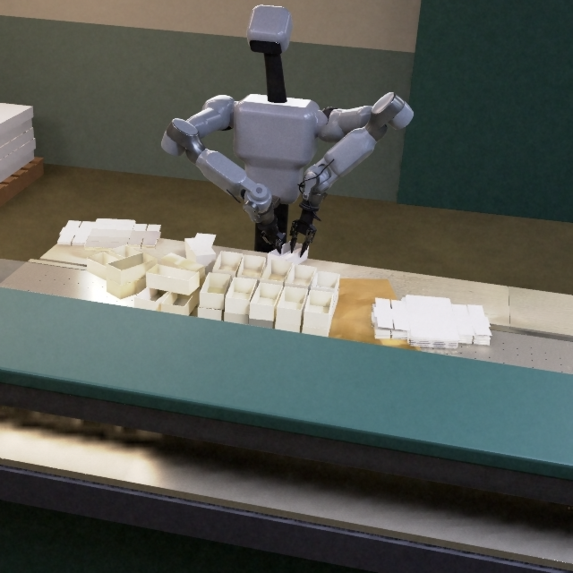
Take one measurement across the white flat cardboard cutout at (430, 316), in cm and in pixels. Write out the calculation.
True size ≈ 37.4 cm
Opposite edges: (374, 312), (488, 322)
Apparent size = √((488 − 374)² + (322 − 312)²) = 114 px
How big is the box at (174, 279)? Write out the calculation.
True size ≈ 17.6 cm
Opposite edges: (145, 274), (199, 284)
Apparent size = √((199 − 145)² + (284 − 274)²) = 55 px
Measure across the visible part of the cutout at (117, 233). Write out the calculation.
True size ≈ 37.6 cm
Opposite edges: (60, 233), (160, 233)
Apparent size = 160 − 60 = 100 px
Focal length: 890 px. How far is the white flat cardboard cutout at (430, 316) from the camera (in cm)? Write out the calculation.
Depth = focal length × true size / apparent size = 890 × 37.4 / 114 = 292.0 cm
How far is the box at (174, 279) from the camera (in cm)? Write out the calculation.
Depth = focal length × true size / apparent size = 890 × 17.6 / 55 = 284.8 cm
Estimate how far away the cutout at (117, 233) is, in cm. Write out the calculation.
Depth = focal length × true size / apparent size = 890 × 37.6 / 100 = 334.6 cm
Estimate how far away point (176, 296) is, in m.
2.95
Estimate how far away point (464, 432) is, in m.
1.92
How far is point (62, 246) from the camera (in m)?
3.29
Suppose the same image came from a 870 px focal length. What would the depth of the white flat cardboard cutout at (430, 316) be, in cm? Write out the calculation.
Depth = focal length × true size / apparent size = 870 × 37.4 / 114 = 285.4 cm
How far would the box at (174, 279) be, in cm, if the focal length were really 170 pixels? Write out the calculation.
Depth = focal length × true size / apparent size = 170 × 17.6 / 55 = 54.4 cm
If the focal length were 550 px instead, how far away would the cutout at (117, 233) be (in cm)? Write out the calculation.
Depth = focal length × true size / apparent size = 550 × 37.6 / 100 = 206.8 cm
